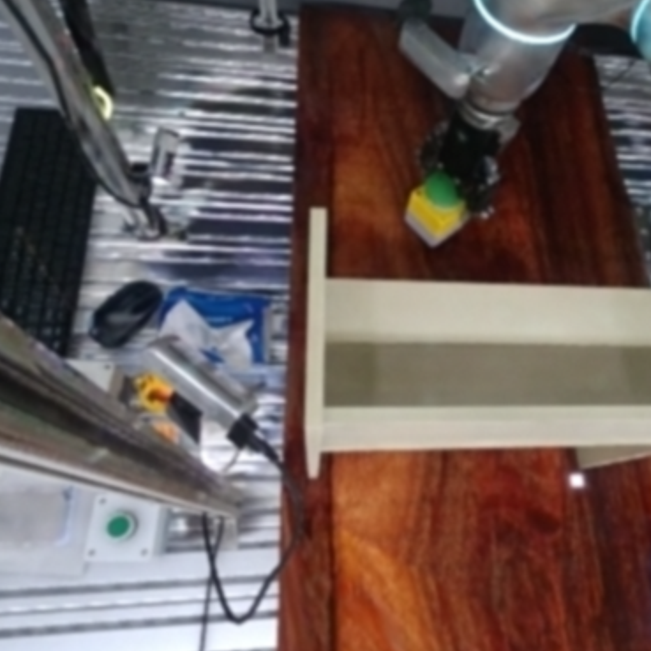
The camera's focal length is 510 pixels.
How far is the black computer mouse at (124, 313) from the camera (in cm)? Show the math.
Real size: about 10.8 cm
Opposite edges: (96, 342), (154, 284)
Size in the image = sqrt((154 - 96)^2 + (342 - 284)^2) = 82 px
Depth = focal length * real size / size in the image = 510 * 10.8 / 82 = 67.2 cm
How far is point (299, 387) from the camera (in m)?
0.72
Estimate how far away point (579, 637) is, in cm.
66.6
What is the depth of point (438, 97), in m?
0.96
